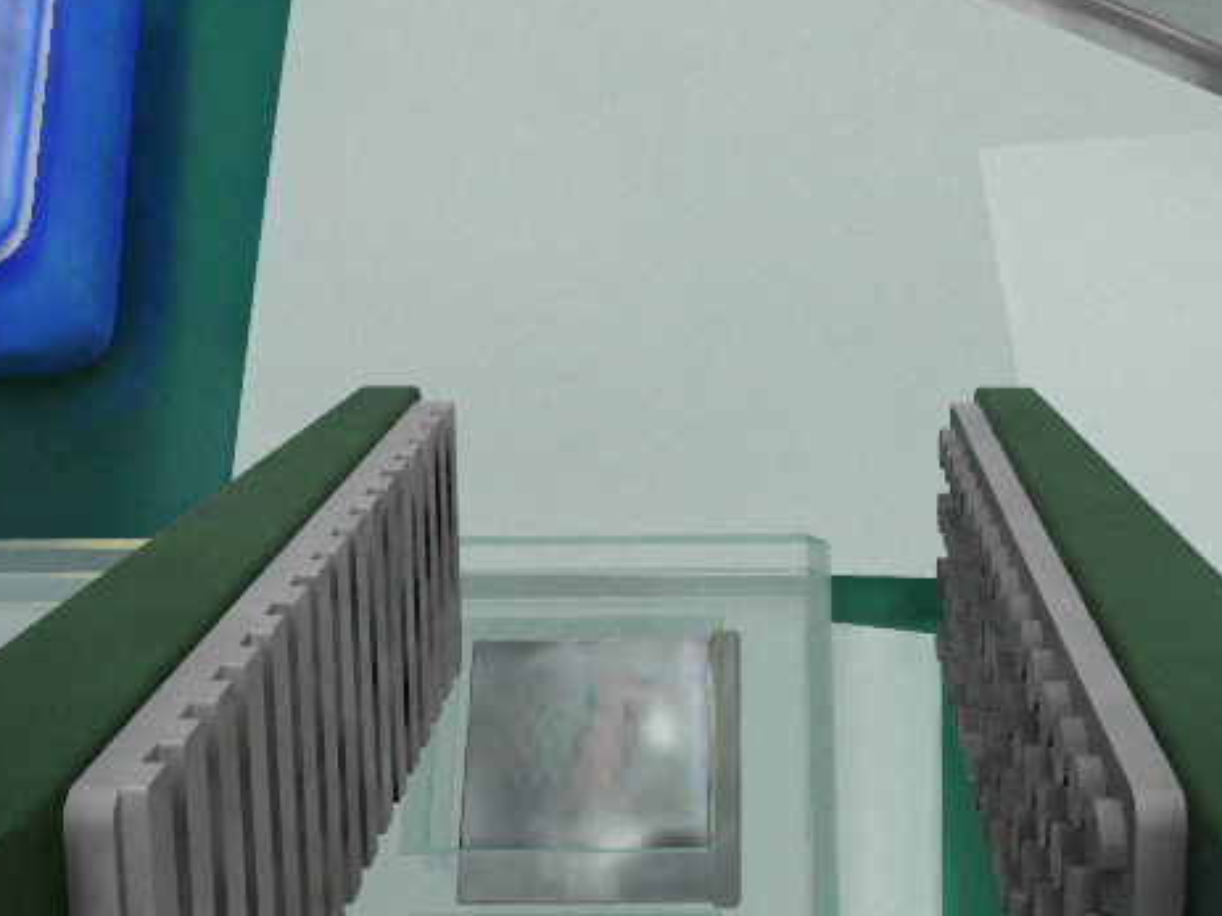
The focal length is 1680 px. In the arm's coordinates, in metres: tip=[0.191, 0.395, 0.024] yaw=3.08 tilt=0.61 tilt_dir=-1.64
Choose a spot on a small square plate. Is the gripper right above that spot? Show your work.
Small square plate: pixel (640, 732)
Where the gripper would land: (711, 672)
Error right in the image ≈ -0.008 m
Error up in the image ≈ -0.005 m
Image right, in the arm's axes = (cos(yaw), sin(yaw)) = (cos(3.08), sin(3.08)) = (-0.998, 0.062)
Image up, in the arm's axes = (-sin(yaw), cos(yaw)) = (-0.062, -0.998)
Move = error right · image right + error up · image up = -0.008 · (-0.998, 0.062) + (-0.005) · (-0.062, -0.998) = (0.008, 0.004) m
New position = tip + move = (0.191, 0.395) + (0.008, 0.004) = (0.199, 0.399) m
Length of the move = √(0.008² + 0.004²) = 0.009 m
Lined up (within 0.02 m)? 0.009 < 0.02, so yes
